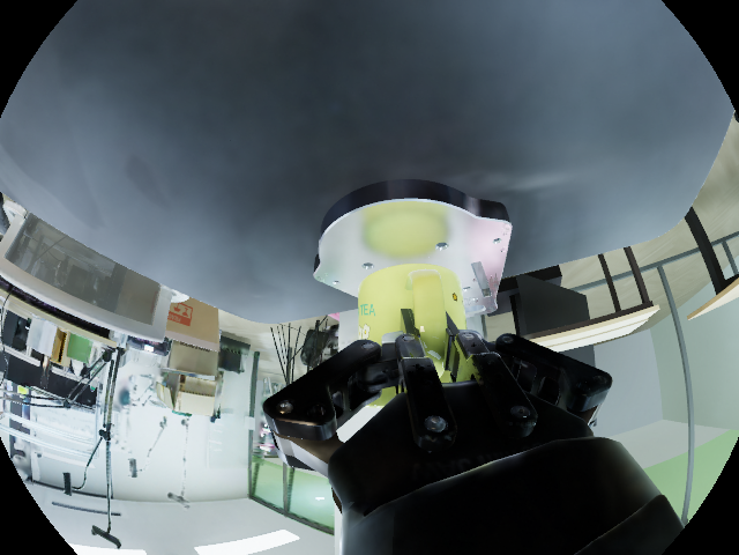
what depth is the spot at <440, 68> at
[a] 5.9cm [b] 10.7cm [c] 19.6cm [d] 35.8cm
b
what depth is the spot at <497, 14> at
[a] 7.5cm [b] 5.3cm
a
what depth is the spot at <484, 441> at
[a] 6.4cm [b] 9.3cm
a
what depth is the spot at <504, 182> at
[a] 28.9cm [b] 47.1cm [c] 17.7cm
c
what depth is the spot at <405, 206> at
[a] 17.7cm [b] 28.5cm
a
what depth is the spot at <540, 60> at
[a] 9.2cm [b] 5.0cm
a
